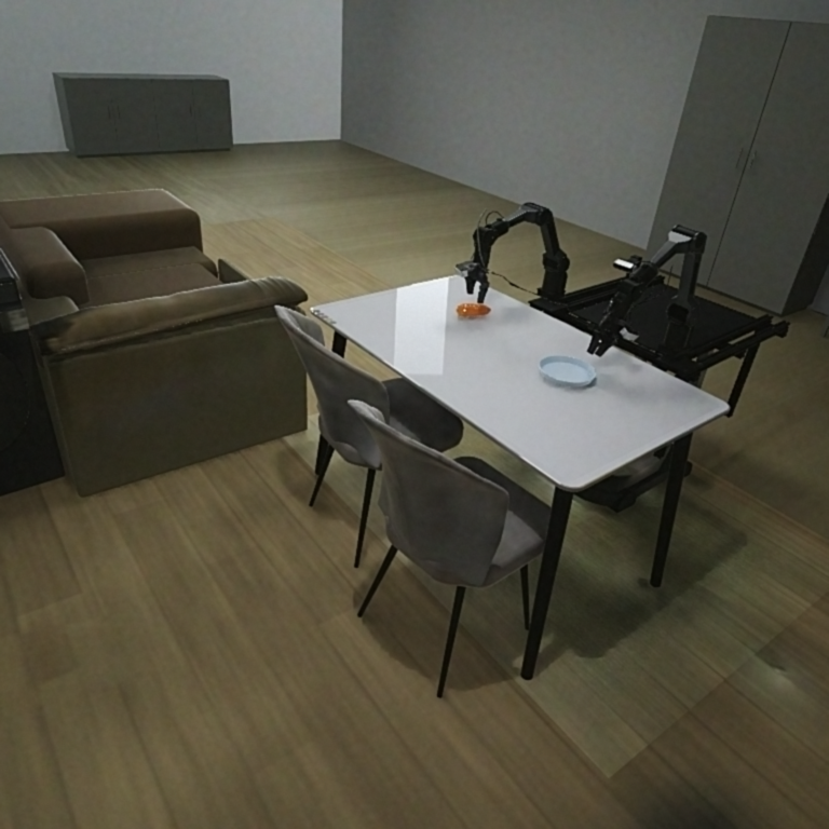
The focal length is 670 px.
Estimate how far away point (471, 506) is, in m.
1.588
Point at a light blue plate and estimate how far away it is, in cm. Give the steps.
Location: (559, 364)
Endpoints: (539, 368), (595, 374)
Size in the image = √((595 - 539)² + (374 - 368)²) = 56 px
Actual size ≈ 17.4 cm
Distance = focal length × actual size / size in the image = 670 × 17.4 / 56 = 208.2 cm
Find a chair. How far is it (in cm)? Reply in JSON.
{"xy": [487, 530], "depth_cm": 163.3}
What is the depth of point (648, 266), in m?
2.033
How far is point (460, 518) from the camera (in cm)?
162.0
